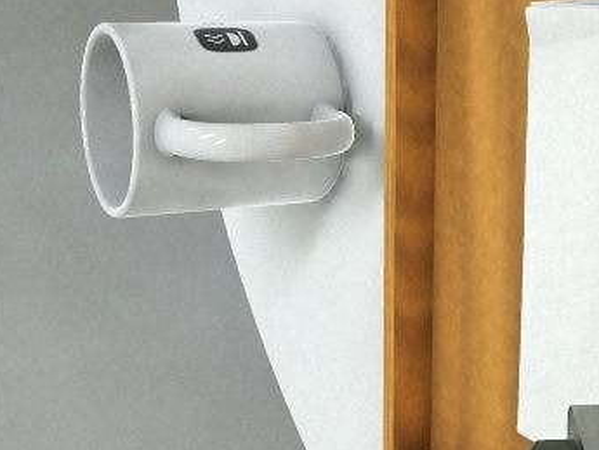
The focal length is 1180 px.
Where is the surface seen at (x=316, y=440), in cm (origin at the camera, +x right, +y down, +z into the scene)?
(0.8, 10.5, 57.3)

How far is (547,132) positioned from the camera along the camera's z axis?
360 millimetres

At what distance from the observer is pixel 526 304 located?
37.8 cm

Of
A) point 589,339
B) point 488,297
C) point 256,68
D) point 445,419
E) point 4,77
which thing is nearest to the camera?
point 589,339

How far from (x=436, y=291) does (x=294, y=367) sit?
0.537ft

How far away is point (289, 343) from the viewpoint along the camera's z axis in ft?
1.946

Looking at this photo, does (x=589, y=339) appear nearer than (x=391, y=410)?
Yes

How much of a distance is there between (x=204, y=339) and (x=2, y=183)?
0.222 m

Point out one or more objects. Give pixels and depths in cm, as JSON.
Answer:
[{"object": "white mug", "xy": [224, 82], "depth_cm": 48.7}]

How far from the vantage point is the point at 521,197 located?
0.388m

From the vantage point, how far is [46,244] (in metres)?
0.967

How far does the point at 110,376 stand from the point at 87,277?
3.90 inches

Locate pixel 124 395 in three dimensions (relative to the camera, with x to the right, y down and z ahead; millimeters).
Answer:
(-129, 126, 881)

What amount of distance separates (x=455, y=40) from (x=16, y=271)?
0.600m

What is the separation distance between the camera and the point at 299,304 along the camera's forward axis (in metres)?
0.577

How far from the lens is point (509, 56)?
387 mm

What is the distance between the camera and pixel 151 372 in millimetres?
902

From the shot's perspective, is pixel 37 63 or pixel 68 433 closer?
pixel 68 433
